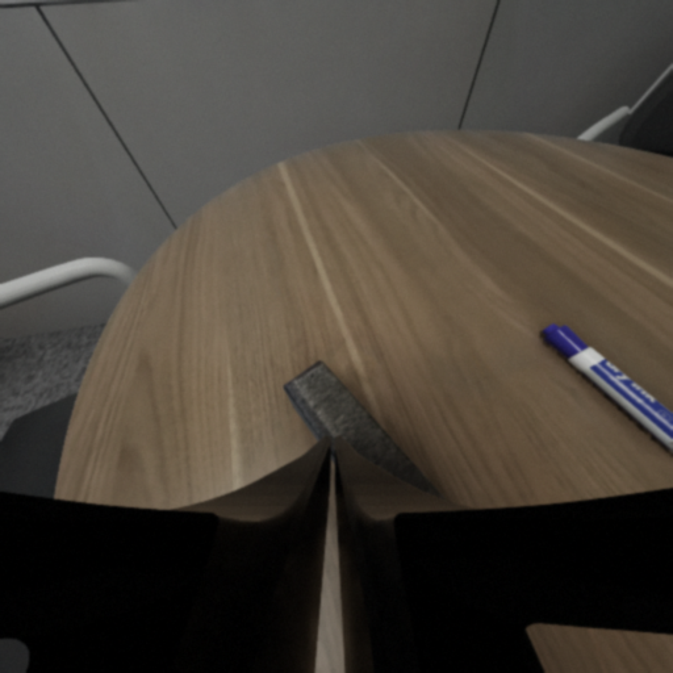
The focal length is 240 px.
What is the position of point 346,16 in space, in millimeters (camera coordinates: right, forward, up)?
(23, 558, 749)

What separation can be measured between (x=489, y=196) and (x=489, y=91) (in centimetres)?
68.9

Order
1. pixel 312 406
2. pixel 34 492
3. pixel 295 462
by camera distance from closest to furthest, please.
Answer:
1. pixel 295 462
2. pixel 312 406
3. pixel 34 492

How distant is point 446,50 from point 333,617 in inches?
42.57

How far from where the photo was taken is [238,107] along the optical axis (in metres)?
0.646

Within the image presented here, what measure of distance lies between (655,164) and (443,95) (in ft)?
1.882

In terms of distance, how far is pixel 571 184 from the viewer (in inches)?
14.44

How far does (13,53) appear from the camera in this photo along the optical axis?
1.687ft

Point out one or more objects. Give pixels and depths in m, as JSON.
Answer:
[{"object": "blue marker", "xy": [618, 384], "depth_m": 0.174}]

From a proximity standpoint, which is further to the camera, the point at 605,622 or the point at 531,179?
the point at 531,179

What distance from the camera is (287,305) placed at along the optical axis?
24.6cm

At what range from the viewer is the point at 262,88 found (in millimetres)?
627

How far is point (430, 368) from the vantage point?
202 millimetres

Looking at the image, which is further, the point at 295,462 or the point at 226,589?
the point at 295,462

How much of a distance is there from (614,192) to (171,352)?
61.9 cm

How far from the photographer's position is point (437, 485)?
156 mm

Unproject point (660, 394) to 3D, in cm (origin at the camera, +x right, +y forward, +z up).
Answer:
(25.1, 18.4, -4.5)

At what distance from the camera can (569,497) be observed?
0.150m
